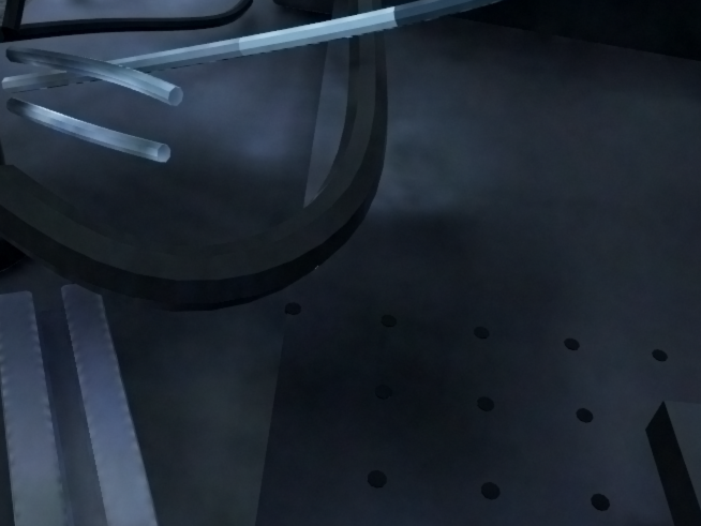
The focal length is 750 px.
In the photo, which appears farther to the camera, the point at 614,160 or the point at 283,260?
the point at 614,160

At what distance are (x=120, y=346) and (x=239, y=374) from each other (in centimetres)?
3.2

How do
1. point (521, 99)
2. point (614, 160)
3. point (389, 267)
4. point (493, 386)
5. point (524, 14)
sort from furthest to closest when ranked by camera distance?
point (524, 14) → point (521, 99) → point (614, 160) → point (389, 267) → point (493, 386)

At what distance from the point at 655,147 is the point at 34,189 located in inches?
9.85

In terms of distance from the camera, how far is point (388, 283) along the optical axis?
0.21m

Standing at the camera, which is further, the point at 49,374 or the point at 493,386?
the point at 493,386

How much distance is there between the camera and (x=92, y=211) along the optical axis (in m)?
0.24

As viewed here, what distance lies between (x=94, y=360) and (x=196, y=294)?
6.2 centimetres

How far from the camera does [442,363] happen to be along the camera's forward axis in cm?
19.1

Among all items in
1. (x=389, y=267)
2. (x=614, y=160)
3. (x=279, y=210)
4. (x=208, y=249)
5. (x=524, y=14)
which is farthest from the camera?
(x=524, y=14)

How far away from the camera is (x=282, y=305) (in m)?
0.22

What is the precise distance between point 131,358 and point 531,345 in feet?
0.35

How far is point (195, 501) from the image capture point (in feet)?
0.55

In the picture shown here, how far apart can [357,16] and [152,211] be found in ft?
0.32

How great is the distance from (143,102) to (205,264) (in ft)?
0.65

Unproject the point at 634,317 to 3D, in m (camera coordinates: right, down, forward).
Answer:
(0.083, 0.016, 0.215)

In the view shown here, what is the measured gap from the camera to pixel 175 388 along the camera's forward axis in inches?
7.51

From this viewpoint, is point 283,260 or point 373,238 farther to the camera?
point 373,238

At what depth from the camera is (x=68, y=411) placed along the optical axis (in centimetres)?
16.0

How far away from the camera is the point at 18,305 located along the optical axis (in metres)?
0.17

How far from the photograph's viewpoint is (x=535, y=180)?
0.870 ft

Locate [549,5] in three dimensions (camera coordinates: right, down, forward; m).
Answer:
(0.095, -0.122, 0.360)

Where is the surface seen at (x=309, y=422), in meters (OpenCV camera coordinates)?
(-0.009, 0.037, 0.172)
